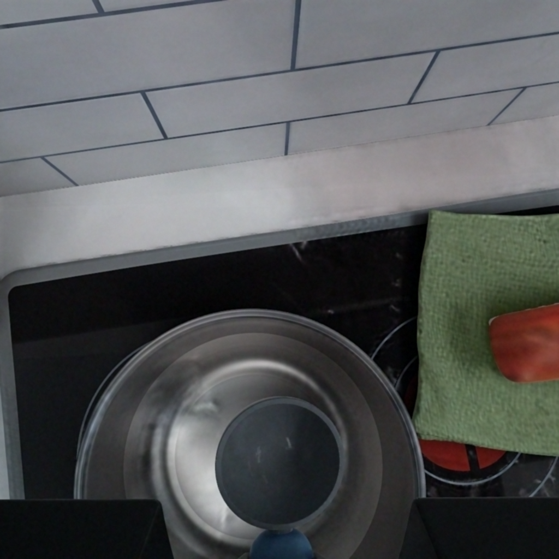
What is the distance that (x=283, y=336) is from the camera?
202mm

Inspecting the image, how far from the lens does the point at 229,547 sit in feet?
0.671

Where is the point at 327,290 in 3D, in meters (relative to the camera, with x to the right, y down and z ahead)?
(0.022, 0.005, 0.220)

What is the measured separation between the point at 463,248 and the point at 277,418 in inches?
4.74

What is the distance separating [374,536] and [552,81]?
0.196 meters

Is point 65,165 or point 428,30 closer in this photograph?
point 428,30

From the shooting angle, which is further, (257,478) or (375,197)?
(375,197)

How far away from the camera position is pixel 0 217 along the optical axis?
226 millimetres

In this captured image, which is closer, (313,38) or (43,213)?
(313,38)

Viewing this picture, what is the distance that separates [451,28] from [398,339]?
0.409 ft

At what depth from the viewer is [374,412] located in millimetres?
195

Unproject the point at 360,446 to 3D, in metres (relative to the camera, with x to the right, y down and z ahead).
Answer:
(0.034, 0.071, 0.208)

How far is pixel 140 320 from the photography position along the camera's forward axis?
21.7 centimetres

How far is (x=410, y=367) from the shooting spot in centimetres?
21.7

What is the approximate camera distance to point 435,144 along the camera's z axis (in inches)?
9.25

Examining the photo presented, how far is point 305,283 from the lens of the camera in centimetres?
22.1

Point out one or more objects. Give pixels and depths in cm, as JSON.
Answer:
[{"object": "blue-handled scoop", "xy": [296, 459], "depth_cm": 15.0}]

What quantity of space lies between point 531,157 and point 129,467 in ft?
0.757
